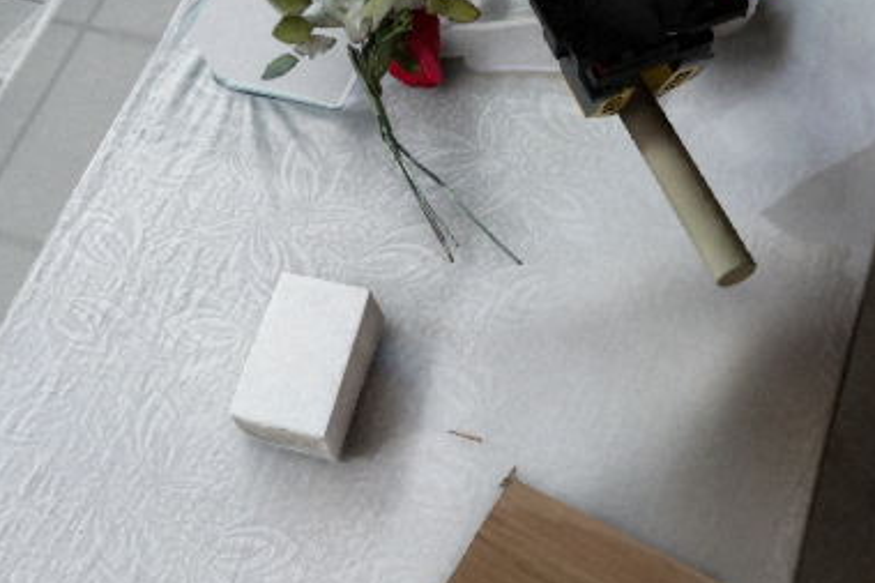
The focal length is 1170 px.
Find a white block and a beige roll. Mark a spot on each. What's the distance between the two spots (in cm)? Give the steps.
White block: at (305, 395), depth: about 68.8 cm
Beige roll: at (719, 233), depth: about 64.9 cm
Difference across the image: about 24.8 cm
Depth difference = 68.8 - 64.9 = 3.9 cm
Straight-line distance = sqrt(difference across the image^2 + depth difference^2) = sqrt(24.8^2 + 3.9^2) = 25.1 cm
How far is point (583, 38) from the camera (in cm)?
64.2
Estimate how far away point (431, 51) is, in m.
0.810
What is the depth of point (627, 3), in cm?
61.0
